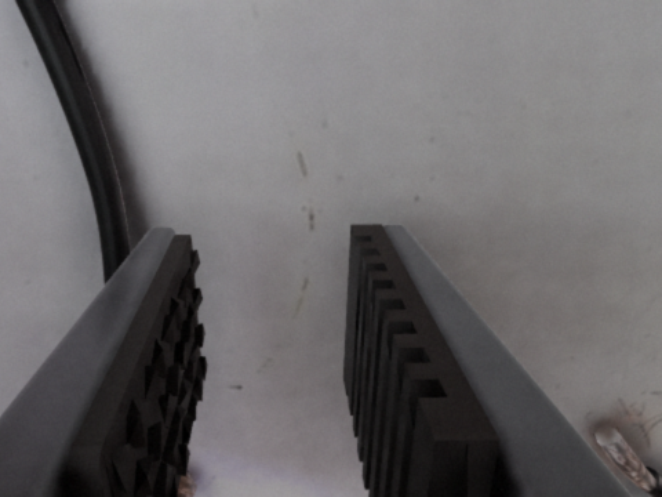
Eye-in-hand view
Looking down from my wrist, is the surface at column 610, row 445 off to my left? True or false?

false

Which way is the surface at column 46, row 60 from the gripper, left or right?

left

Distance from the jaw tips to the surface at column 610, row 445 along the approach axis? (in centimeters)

2.2 cm

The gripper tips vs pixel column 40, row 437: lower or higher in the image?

higher

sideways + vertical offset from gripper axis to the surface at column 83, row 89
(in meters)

0.030 m left, 0.027 m up

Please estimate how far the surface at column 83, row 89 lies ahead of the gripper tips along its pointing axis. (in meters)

0.022 m

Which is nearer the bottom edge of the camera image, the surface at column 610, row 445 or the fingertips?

the surface at column 610, row 445

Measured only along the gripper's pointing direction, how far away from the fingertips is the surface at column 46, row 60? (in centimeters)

2.1 cm

